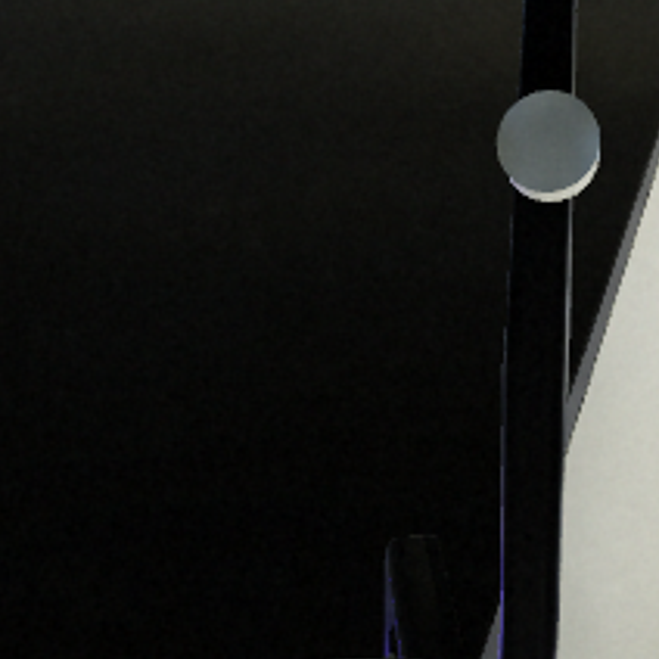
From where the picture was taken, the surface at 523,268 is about 0.15 m away.
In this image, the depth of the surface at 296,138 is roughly 0.55 m.
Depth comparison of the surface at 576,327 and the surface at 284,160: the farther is the surface at 284,160.
